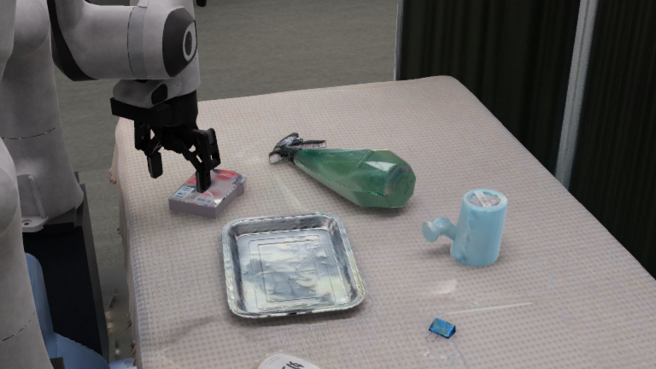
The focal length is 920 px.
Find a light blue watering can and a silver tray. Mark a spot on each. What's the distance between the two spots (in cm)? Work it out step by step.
Light blue watering can: pixel (472, 250), depth ≈ 131.5 cm
Silver tray: pixel (319, 259), depth ≈ 134.6 cm
Offset across the image ≈ 22.2 cm
Depth offset = 134.6 − 131.5 = 3.1 cm
Straight-line distance = √(offset across the image² + depth offset²) = √(22.2² + 3.1²) = 22.4 cm
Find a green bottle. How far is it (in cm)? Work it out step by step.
Location: (386, 184)
Edges: (354, 148), (354, 203)
Apparent size = 203 − 148 = 55 px
True size ≈ 8.8 cm
Depth = focal length × true size / apparent size = 920 × 8.8 / 55 = 147.2 cm
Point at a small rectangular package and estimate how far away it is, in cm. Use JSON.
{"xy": [223, 189], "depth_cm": 148.6}
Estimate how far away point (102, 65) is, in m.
1.179
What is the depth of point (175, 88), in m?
1.286
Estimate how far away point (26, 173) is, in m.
1.383
